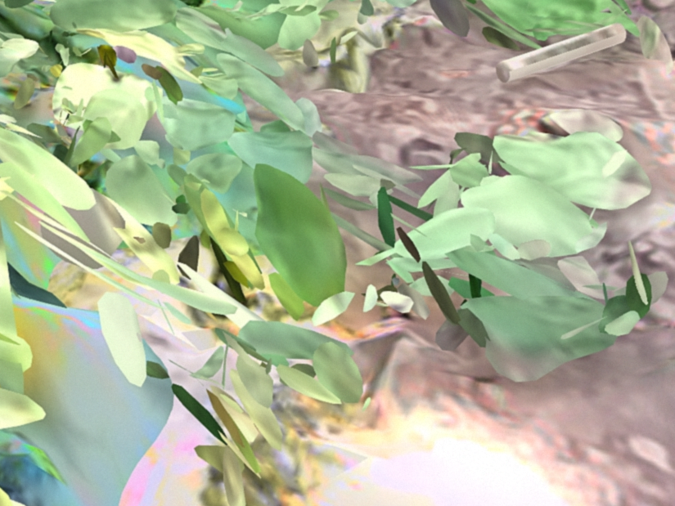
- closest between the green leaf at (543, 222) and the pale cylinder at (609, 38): green leaf
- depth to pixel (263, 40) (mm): 931
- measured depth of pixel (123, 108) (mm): 773
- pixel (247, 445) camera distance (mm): 600
